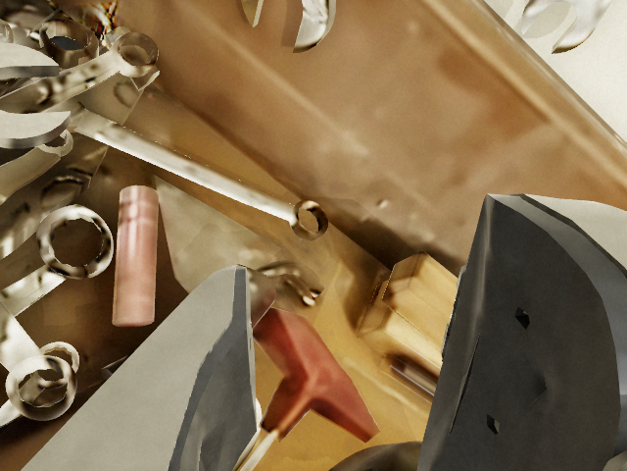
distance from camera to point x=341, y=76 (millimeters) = 264
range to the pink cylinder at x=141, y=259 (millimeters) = 228
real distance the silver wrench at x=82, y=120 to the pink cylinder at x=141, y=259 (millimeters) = 83
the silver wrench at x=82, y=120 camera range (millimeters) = 252
